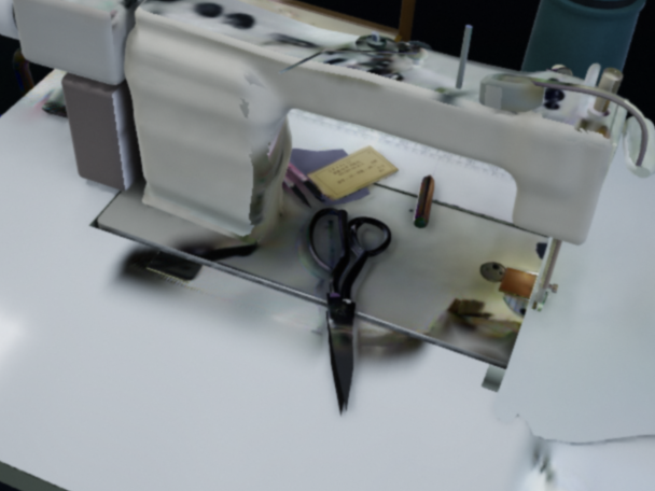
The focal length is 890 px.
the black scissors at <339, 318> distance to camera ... 0.800 meters
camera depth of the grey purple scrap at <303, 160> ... 0.960 meters
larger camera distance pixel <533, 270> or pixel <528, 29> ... Pixel <528, 29>
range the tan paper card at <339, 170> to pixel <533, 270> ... 0.229 meters
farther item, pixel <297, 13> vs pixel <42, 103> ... Pixel <297, 13>
